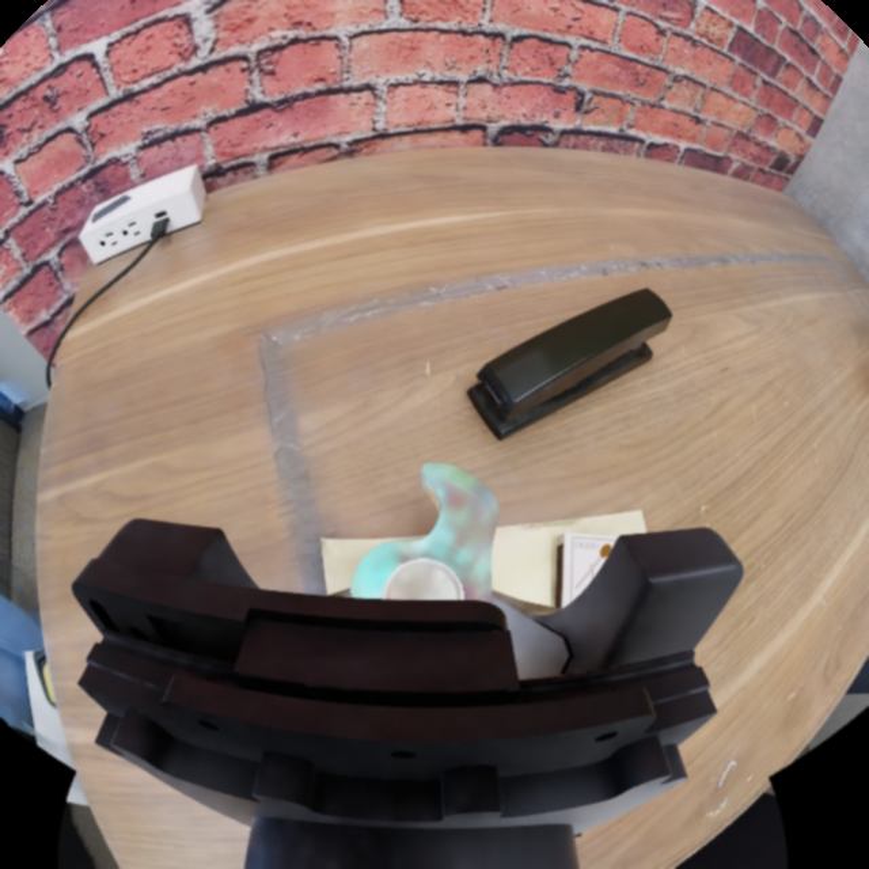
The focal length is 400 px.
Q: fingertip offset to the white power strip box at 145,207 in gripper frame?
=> Left 27.9 cm, up 20.5 cm and forward 25.0 cm
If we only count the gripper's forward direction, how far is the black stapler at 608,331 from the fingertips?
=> 11.8 cm
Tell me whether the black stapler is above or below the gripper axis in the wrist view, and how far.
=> Up 8.4 cm
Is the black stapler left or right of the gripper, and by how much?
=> Right 11.4 cm
